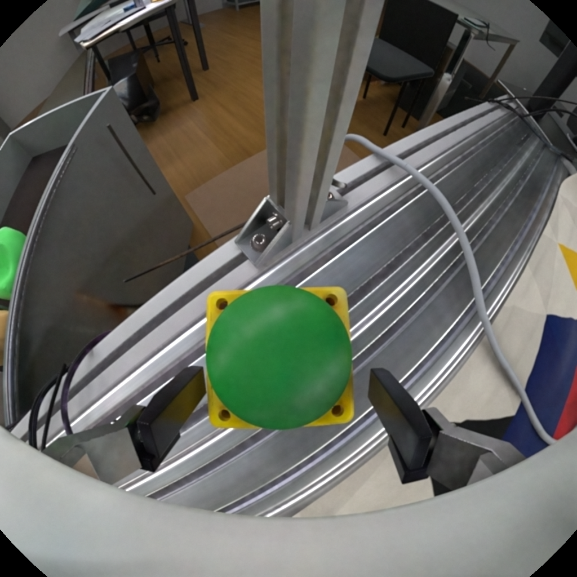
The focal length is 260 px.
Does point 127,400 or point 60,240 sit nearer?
point 127,400

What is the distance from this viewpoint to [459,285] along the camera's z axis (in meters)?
0.200

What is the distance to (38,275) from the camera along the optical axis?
295 mm

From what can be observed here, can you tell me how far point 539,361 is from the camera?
0.578ft

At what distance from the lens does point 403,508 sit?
3.0cm

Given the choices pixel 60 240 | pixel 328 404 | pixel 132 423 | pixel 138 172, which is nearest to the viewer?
pixel 132 423

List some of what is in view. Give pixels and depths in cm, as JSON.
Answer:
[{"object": "push-button box", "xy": [285, 348], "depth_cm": 9.4}, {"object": "grey cord", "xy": [476, 280], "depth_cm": 17.6}]

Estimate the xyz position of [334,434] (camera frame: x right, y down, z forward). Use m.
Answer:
(0.035, 0.109, 0.169)

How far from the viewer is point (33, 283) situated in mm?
284

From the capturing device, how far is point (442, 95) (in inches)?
35.60

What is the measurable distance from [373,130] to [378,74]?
1.543ft

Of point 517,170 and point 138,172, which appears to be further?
point 138,172

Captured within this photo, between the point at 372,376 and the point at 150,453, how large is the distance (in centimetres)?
10.0

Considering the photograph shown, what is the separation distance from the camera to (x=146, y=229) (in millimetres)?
661

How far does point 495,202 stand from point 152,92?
1.887m

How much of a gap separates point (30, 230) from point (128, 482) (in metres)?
0.407

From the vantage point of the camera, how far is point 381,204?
8.63 inches

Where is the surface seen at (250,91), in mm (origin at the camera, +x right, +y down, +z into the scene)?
(-238, -1233, 1284)
